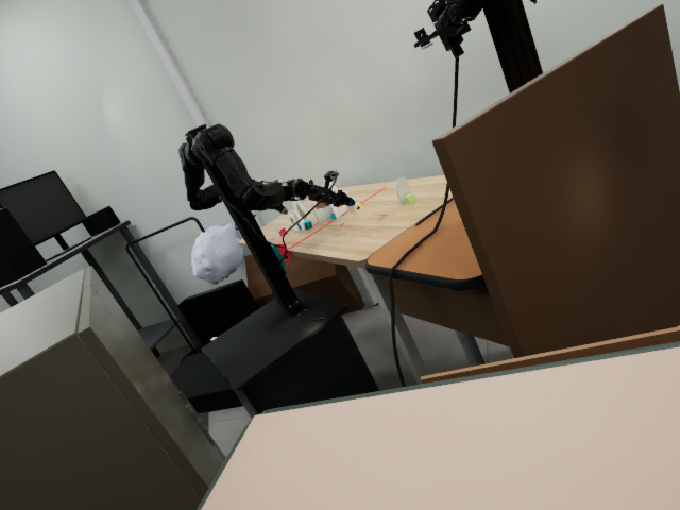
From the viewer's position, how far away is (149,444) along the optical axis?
72.9cm

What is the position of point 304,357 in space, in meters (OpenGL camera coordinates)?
(-0.124, -0.359, -1.559)

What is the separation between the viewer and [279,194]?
4.694 ft

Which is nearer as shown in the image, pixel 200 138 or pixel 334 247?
pixel 200 138

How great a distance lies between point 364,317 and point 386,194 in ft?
3.277

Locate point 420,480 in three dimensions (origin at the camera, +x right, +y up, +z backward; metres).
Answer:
(0.084, -0.235, -0.464)

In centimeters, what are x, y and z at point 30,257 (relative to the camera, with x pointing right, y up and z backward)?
(-173.6, -1.5, -250.0)

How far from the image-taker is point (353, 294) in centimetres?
265.4

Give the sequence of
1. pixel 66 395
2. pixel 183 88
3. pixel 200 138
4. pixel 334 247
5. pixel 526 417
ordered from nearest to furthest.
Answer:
pixel 526 417 → pixel 66 395 → pixel 200 138 → pixel 334 247 → pixel 183 88

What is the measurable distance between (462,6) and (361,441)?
0.887 meters

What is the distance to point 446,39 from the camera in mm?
1067

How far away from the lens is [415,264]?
1.078 meters

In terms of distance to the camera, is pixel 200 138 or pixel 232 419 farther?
pixel 232 419

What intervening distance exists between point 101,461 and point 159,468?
9.1cm

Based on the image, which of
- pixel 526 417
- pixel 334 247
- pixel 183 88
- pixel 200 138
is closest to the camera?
pixel 526 417

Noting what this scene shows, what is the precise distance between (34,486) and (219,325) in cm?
219.6

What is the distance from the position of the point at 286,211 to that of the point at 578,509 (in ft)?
5.308

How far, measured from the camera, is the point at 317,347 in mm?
1582

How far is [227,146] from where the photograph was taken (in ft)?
4.632

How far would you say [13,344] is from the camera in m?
0.794

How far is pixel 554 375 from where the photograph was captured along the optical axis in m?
0.512

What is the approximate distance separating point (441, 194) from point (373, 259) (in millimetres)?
435

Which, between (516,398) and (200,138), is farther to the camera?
(200,138)
